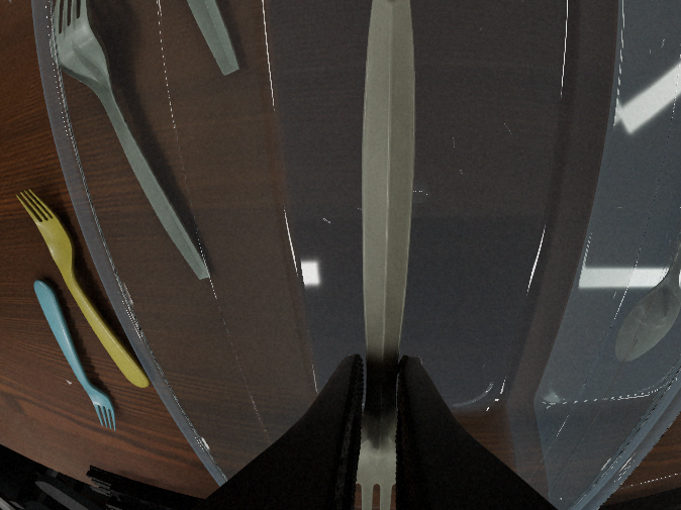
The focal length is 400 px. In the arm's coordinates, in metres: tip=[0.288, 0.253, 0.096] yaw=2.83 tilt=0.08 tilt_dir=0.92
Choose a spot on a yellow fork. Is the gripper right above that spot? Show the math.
Yellow fork: at (60, 238)
Going straight down, the gripper lands at: (389, 232)
Gap right in the image ≈ -0.190 m
Gap up in the image ≈ -0.008 m
Image right, in the arm's axes = (cos(yaw), sin(yaw)) = (cos(2.83), sin(2.83)) = (-0.952, 0.307)
Image up, in the arm's axes = (-sin(yaw), cos(yaw)) = (-0.307, -0.952)
Move = gap right * image right + gap up * image up = -0.190 * (-0.952, 0.307) + (-0.008) * (-0.307, -0.952) = (0.183, -0.051) m
New position = tip + move = (0.288, 0.253) + (0.183, -0.051) = (0.471, 0.202) m
Length of the move = sqrt(0.183^2 + (-0.051)^2) = 0.190 m
Lined up (within 0.02 m)? 0.190 >= 0.02, so no
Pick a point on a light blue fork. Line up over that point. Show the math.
Light blue fork: at (55, 313)
Going straight down, the gripper lands at: (389, 232)
Gap right in the image ≈ -0.224 m
Gap up in the image ≈ -0.064 m
Image right, in the arm's axes = (cos(yaw), sin(yaw)) = (cos(2.83), sin(2.83)) = (-0.952, 0.307)
Image up, in the arm's axes = (-sin(yaw), cos(yaw)) = (-0.307, -0.952)
Move = gap right * image right + gap up * image up = -0.224 * (-0.952, 0.307) + (-0.064) * (-0.307, -0.952) = (0.233, -0.008) m
New position = tip + move = (0.288, 0.253) + (0.233, -0.008) = (0.521, 0.245) m
Length of the move = sqrt(0.233^2 + (-0.008)^2) = 0.233 m
Lined up already (within 0.02 m)? 0.233 >= 0.02, so no
